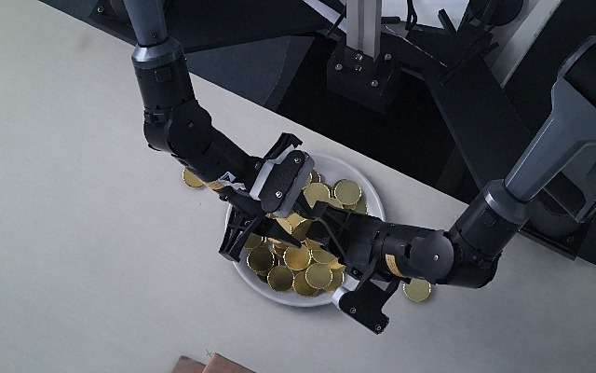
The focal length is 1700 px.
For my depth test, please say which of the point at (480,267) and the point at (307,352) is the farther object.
I think the point at (307,352).
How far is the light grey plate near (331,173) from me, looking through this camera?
The camera is 2.15 m from the light grey plate near (331,173).
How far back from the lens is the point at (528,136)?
Roughly 2.14 m.
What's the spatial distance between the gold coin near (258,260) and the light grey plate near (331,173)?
0.15 m or so.
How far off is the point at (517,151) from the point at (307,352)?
0.37 m
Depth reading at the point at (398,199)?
The camera is 2.14 m from the point at (398,199).
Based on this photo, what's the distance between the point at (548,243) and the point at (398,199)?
Around 0.20 m.
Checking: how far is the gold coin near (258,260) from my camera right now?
Close to 2.11 m.
